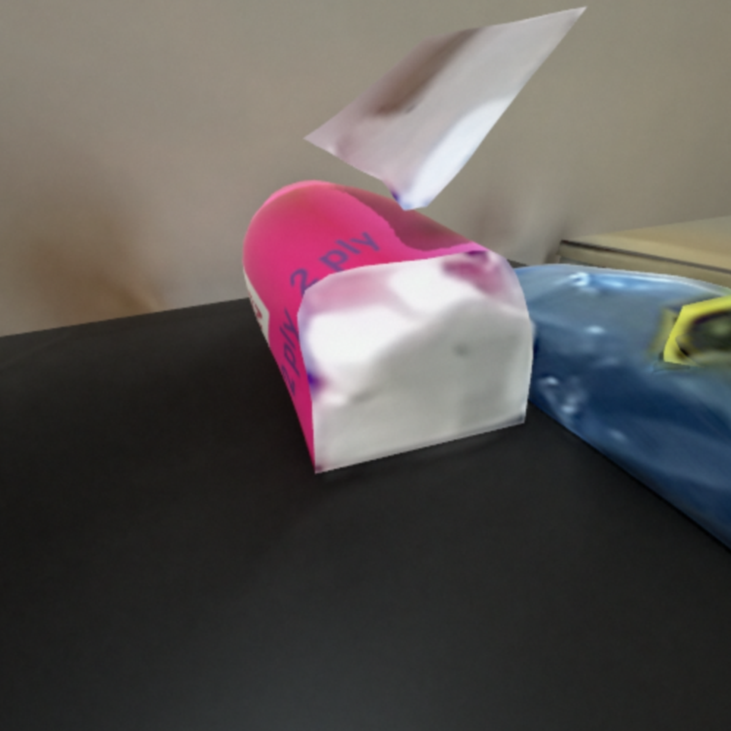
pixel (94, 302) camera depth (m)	0.222
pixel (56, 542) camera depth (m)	0.083
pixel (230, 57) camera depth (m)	0.186
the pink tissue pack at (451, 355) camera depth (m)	0.101
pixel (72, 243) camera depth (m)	0.201
